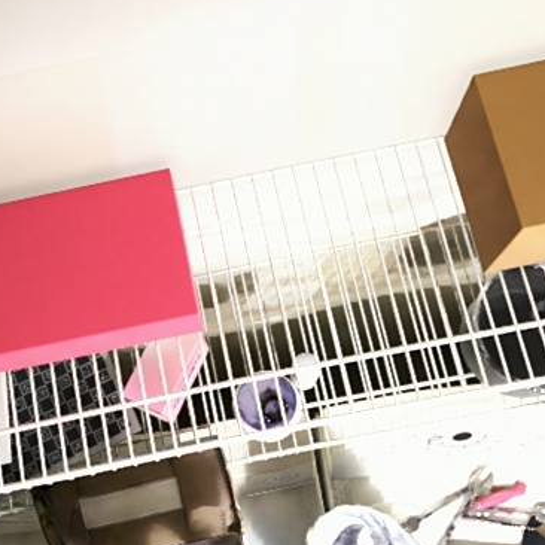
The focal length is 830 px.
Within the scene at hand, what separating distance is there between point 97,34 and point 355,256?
866mm

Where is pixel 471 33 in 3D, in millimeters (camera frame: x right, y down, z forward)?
(192, -233, 836)

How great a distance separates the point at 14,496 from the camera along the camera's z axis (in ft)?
4.720

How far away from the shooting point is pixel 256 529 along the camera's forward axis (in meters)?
1.562

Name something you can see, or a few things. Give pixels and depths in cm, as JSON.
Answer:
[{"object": "box", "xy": [17, 307], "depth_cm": 88.9}]

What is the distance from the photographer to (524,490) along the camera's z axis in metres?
1.580

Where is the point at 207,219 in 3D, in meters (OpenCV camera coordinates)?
(-0.091, -0.074, 1.156)

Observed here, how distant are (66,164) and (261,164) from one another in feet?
0.800

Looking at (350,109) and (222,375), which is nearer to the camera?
(350,109)

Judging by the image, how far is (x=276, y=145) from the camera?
0.977 metres

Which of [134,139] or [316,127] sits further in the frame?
[316,127]

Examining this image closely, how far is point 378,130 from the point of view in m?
1.002

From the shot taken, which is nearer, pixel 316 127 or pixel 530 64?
pixel 530 64

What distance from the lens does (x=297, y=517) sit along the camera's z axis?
1.571 meters

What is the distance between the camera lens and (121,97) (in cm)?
79.5

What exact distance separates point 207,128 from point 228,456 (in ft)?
2.613

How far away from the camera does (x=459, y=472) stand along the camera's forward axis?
5.244 feet

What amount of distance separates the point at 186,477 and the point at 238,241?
0.374m
